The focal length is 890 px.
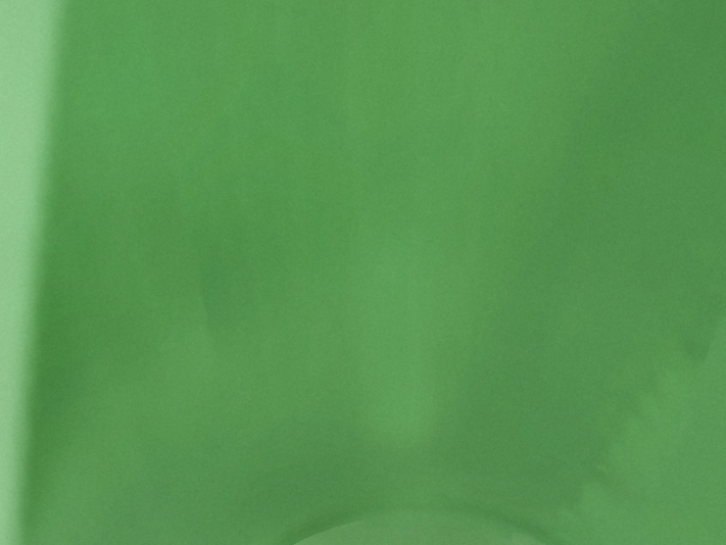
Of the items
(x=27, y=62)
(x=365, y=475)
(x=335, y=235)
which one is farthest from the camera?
(x=365, y=475)

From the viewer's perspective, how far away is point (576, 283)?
87 millimetres

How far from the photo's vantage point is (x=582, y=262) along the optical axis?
0.281 feet

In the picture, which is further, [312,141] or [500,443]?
[500,443]

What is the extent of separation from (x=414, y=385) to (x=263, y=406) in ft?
0.06

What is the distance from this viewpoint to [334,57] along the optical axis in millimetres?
77

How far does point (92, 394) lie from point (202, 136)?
2.4cm

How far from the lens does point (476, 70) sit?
7.8 centimetres

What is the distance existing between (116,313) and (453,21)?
0.125 ft

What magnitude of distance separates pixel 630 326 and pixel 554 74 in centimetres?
2.6

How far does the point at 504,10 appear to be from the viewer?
0.07 metres

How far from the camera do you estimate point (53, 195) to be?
0.07 meters

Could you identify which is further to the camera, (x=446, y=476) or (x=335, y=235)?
(x=446, y=476)

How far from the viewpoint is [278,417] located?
0.319 feet

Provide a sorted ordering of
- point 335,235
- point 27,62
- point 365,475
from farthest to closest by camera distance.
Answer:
point 365,475 → point 335,235 → point 27,62

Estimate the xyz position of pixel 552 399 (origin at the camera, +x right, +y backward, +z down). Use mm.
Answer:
(21, -96, 14)

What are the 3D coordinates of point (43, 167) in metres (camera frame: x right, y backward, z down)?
(-0.024, -0.066, -0.008)

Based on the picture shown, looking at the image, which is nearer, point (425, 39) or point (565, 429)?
point (425, 39)

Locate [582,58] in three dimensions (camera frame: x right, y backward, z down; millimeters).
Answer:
(19, -75, -18)

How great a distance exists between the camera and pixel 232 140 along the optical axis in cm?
7.7

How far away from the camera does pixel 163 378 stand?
84 millimetres

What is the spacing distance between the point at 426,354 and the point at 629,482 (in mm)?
26
